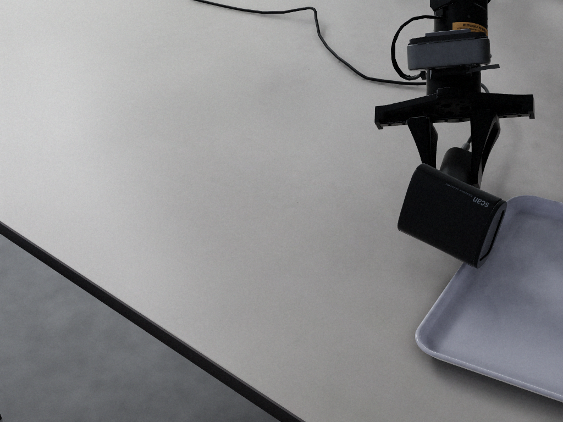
The range from the camera to the black barcode scanner seen at column 467, row 214 is 97 centimeters.
Relative to the camera, the black cable seen at column 373, row 79 sits at a depth of 135 centimeters.
Of the point at column 121, row 312 and the point at column 379, row 87, the more remote from the camera is the point at column 379, row 87.
Measured point to point, the point at column 379, row 81 and the black barcode scanner seen at column 467, row 214 are 42 centimeters apart.
From the viewpoint of this photo, the point at column 379, row 81 is 134 centimeters away.
